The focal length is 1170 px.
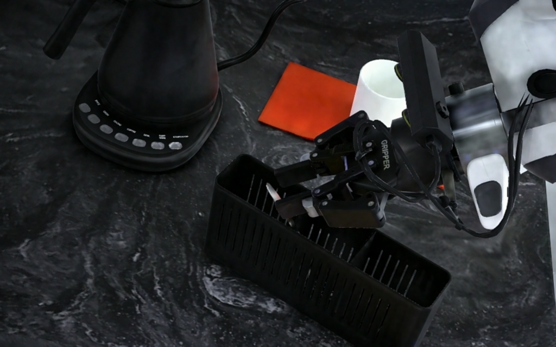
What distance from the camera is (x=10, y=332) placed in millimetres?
1150

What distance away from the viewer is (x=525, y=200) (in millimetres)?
1419

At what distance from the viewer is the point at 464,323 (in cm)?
126.5

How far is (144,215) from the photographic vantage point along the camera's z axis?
1.289 meters

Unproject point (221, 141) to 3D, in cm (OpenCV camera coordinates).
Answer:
(-6.7, -3.9, 139.5)

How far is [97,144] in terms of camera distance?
1.322 metres

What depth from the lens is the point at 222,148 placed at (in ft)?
4.548

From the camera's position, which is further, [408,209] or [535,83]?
[408,209]

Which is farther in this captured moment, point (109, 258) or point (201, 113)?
point (201, 113)

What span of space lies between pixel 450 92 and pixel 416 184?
9.2cm

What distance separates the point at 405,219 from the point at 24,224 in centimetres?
43.4

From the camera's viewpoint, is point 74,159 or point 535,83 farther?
point 74,159

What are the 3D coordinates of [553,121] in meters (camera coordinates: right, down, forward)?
(0.222, -0.042, 0.940)

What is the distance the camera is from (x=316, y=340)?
1.212 meters

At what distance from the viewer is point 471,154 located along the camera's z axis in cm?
105.1

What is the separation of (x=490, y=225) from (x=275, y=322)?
0.904 ft

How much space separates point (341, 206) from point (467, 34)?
585mm
